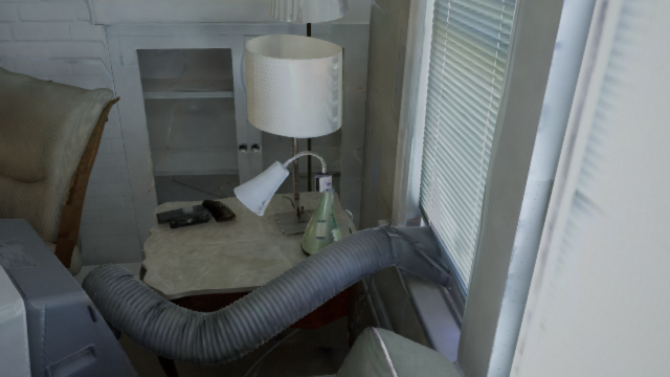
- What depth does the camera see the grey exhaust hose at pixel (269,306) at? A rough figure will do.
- about 1.4 metres
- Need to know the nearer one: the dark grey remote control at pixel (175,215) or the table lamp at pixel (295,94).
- the table lamp
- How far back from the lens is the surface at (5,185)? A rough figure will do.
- about 1.8 metres
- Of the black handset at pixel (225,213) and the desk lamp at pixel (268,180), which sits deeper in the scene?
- the black handset
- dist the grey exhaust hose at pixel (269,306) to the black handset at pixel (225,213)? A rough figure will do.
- about 0.6 metres
